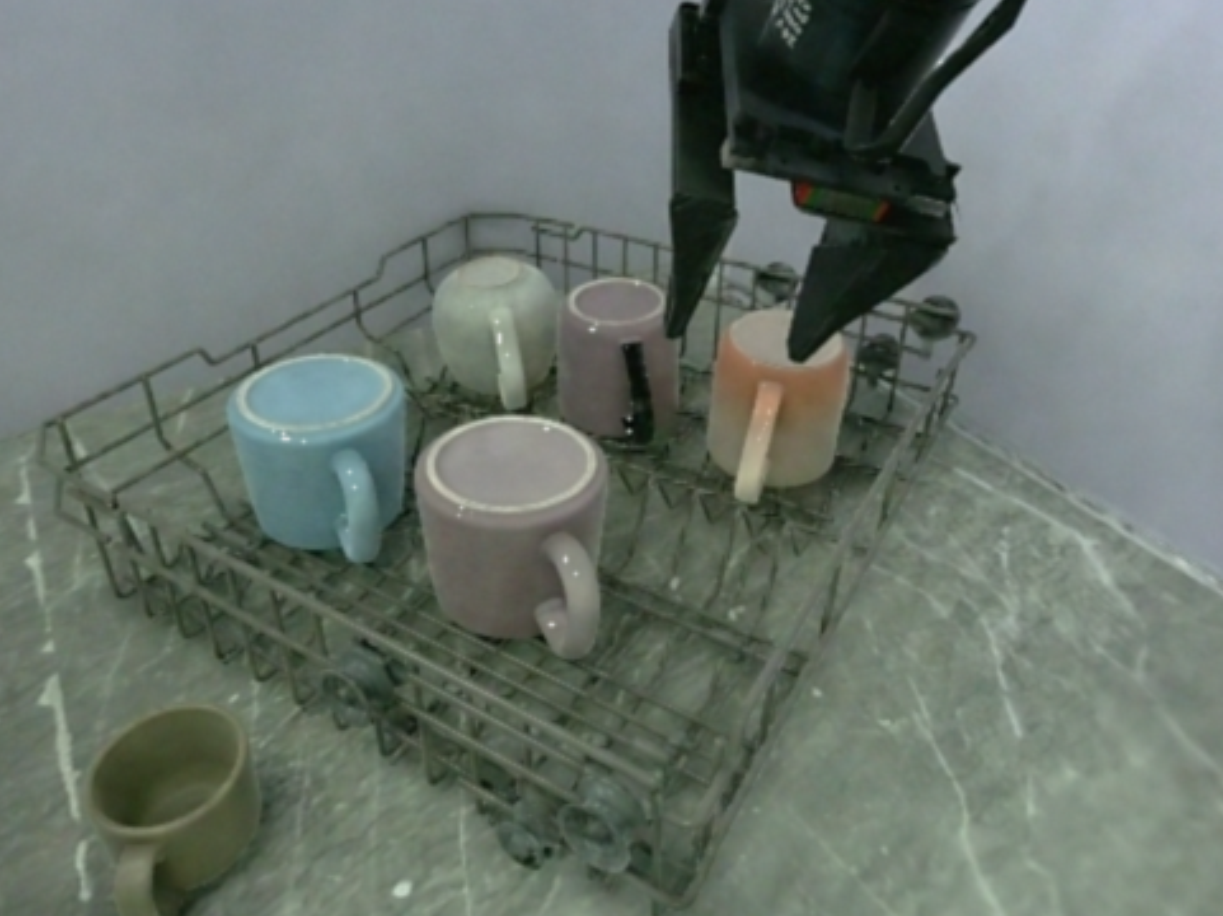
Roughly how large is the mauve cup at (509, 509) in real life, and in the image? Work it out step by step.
Actual size ≈ 12.2 cm
Opposite edges: (501, 638), (515, 417)
Size in the image = √((515 − 501)² + (638 − 417)²) = 221 px
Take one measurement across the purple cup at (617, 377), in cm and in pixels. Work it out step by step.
Actual size ≈ 11.7 cm
Opposite edges: (617, 277), (617, 437)
Size in the image = 437 − 277 = 160 px
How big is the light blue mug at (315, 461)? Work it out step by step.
Actual size ≈ 12.1 cm
Opposite edges: (315, 356), (315, 549)
Size in the image = 549 − 356 = 193 px
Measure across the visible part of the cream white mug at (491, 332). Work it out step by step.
Actual size ≈ 10.6 cm
Opposite edges: (463, 386), (528, 264)
Size in the image = √((528 − 463)² + (386 − 264)²) = 138 px
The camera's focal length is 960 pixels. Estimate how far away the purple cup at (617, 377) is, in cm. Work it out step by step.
Distance = focal length × actual size ÷ size in the image = 960 × 11.7 ÷ 160 = 70.2 cm
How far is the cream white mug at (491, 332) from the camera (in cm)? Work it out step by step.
Distance = focal length × actual size ÷ size in the image = 960 × 10.6 ÷ 138 = 73.7 cm
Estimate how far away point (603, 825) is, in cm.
33.6
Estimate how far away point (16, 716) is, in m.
0.49
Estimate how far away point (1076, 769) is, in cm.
45.9
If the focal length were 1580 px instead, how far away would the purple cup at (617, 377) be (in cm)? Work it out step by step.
Distance = focal length × actual size ÷ size in the image = 1580 × 11.7 ÷ 160 = 115.5 cm
